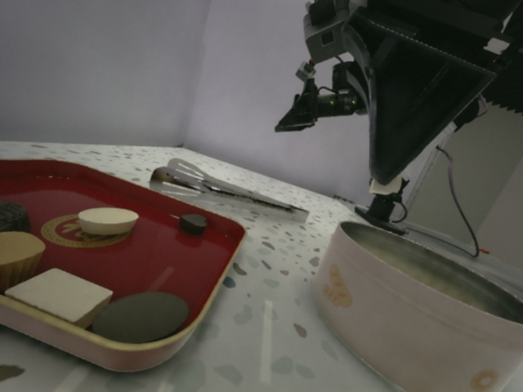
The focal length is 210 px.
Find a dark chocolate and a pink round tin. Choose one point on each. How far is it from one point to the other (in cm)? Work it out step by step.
Dark chocolate: pixel (186, 224), depth ≈ 21.1 cm
Pink round tin: pixel (412, 309), depth ≈ 11.9 cm
Gap across the image ≈ 16.5 cm
Depth gap = 21.1 - 11.9 = 9.2 cm
Total distance = √(gap across the image² + depth gap²) = √(16.5² + 9.2²) = 18.9 cm
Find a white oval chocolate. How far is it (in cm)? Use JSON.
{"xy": [126, 220], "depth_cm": 17.3}
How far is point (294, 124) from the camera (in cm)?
50.2
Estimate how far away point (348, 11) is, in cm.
18.6
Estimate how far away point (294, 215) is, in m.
0.379
